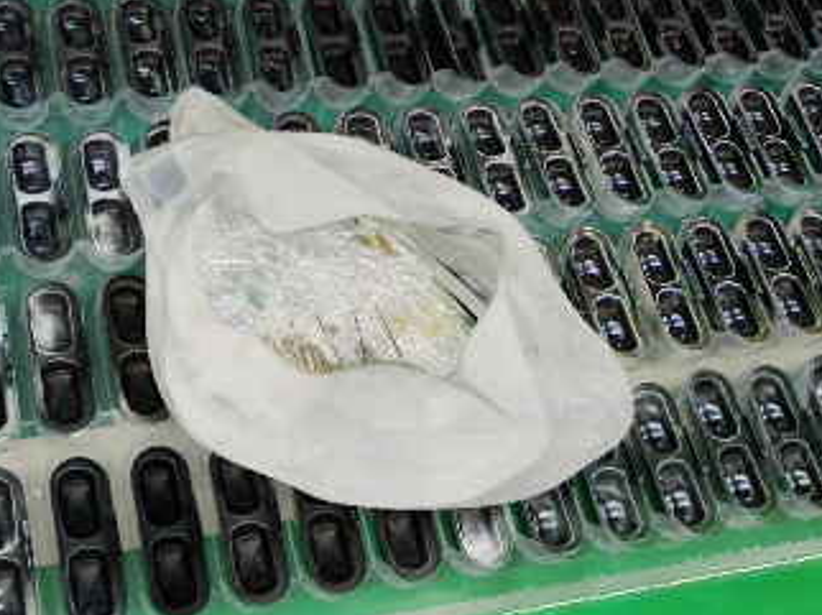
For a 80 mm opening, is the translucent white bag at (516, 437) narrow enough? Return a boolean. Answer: false
